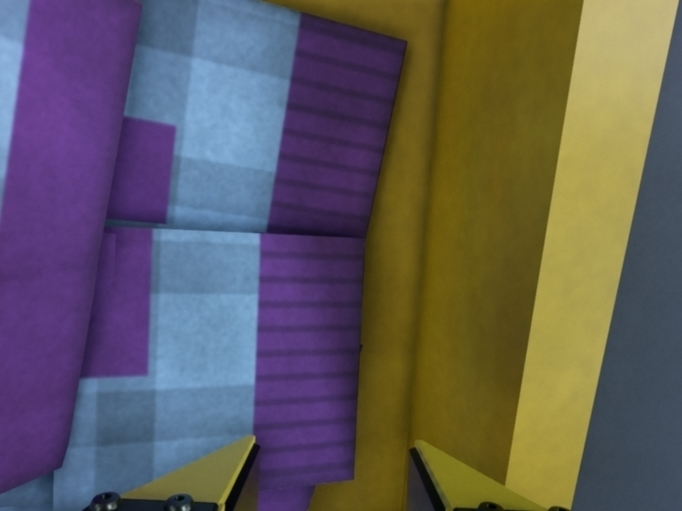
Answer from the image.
Of the point at (191, 108) and the point at (678, 352), the one with the larger depth is the point at (678, 352).
Taking depth into account, the point at (471, 275) and the point at (508, 420) are 4 cm apart.
In the real scene, the point at (187, 303) and the point at (191, 108) are separated by 5 cm, point to point.
distance from the point at (678, 352) to the point at (350, 64) is roughly 19 cm
